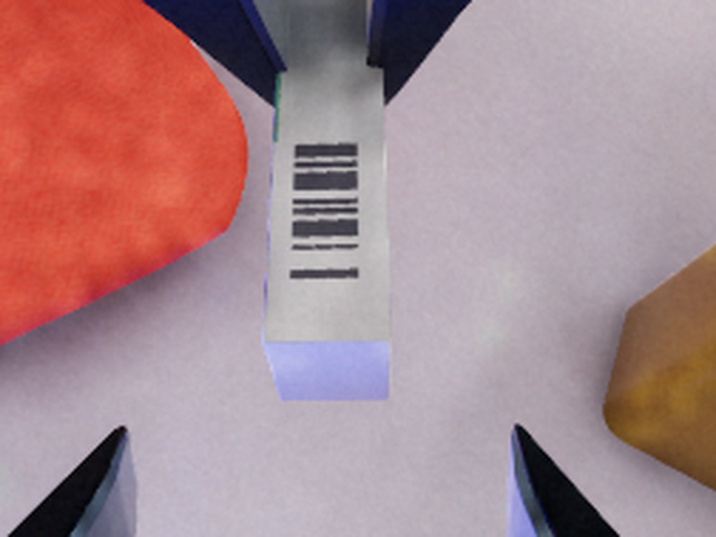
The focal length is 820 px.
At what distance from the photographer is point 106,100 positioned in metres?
0.23

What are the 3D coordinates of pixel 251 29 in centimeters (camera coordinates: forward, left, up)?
(13.6, 1.8, 4.0)

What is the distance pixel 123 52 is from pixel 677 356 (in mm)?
183

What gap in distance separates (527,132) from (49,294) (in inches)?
7.49

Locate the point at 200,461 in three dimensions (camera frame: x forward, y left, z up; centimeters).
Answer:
(22.4, 4.3, -5.2)

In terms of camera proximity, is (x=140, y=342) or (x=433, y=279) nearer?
(x=140, y=342)

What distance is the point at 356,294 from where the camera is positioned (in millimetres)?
130

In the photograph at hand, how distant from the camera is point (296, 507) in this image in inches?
8.90

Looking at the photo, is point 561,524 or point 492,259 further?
point 492,259

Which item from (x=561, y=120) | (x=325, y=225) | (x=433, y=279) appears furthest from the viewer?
(x=561, y=120)

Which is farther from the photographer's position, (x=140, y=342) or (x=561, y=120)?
(x=561, y=120)

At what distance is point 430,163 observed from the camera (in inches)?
11.69

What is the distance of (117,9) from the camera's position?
0.806ft

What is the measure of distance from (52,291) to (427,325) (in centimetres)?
11.5

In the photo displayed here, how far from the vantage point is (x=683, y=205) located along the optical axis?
32.6cm

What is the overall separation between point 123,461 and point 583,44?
0.30 metres

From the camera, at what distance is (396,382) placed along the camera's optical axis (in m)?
0.25

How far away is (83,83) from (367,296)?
13.5cm

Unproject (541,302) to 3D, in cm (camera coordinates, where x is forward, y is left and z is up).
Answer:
(28.3, -6.3, -1.2)

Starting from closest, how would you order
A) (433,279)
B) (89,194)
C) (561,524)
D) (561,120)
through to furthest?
1. (561,524)
2. (89,194)
3. (433,279)
4. (561,120)

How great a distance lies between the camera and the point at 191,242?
0.751ft

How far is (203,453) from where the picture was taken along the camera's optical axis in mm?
225

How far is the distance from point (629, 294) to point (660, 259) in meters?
0.02
